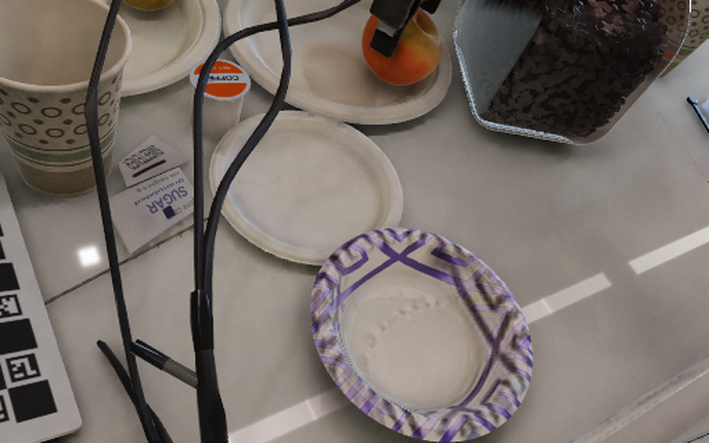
| the purple patterned paper plate at [392, 294] camera depth | 43.1 cm. |
| Euclidean point [362, 200]–point [572, 263] | 18.8 cm. |
| point [402, 188] behind point [201, 224] (depth) | 22.0 cm. |
| closer: point [572, 263] or the sugar packets at [130, 206] | The sugar packets at [130, 206]. |
| far object point [362, 200] vs point [517, 440] | Point [362, 200]. |
| measured depth of the small white packet at [153, 151] | 44.0 cm. |
| point [129, 288] observed depth | 37.9 cm. |
